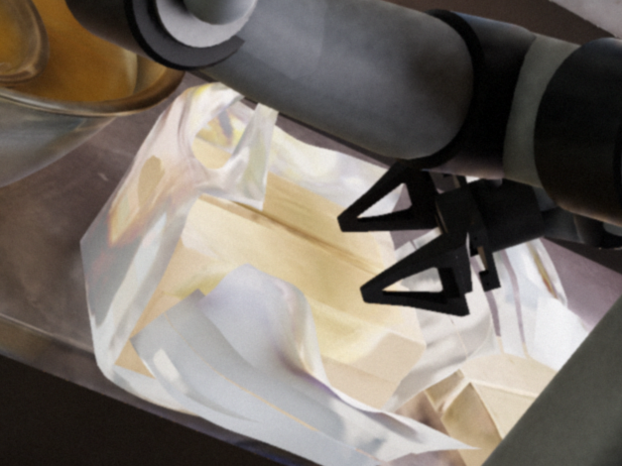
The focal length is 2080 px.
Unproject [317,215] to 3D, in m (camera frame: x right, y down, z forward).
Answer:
(0.006, -0.014, 1.661)

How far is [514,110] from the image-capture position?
1108mm

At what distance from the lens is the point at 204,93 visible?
5.151 feet

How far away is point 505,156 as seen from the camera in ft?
3.69

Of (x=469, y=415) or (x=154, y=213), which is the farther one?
(x=469, y=415)

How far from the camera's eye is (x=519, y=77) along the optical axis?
3.652 ft

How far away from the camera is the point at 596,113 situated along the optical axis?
1053mm

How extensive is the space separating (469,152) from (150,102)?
19.95 inches

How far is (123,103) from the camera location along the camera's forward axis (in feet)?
5.07

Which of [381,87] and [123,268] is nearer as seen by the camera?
[381,87]

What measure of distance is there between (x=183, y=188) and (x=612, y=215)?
50.2cm

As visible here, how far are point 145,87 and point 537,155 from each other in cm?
61.6

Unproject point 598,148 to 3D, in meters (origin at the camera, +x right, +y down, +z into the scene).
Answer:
(0.146, -0.043, 1.050)

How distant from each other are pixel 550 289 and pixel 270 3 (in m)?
0.81

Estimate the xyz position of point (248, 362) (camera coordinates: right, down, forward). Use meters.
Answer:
(-0.045, 0.094, 1.511)

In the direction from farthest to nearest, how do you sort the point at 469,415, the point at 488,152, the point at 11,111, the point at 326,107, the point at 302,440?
the point at 469,415, the point at 302,440, the point at 11,111, the point at 488,152, the point at 326,107

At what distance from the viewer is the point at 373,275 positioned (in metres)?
1.63

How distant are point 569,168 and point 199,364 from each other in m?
0.53

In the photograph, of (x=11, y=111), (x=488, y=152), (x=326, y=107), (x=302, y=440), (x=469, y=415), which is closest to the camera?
(x=326, y=107)

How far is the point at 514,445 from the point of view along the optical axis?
1216mm

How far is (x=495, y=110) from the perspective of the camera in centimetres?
110.4

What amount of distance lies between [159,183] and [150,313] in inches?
4.27

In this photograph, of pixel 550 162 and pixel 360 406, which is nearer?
pixel 550 162
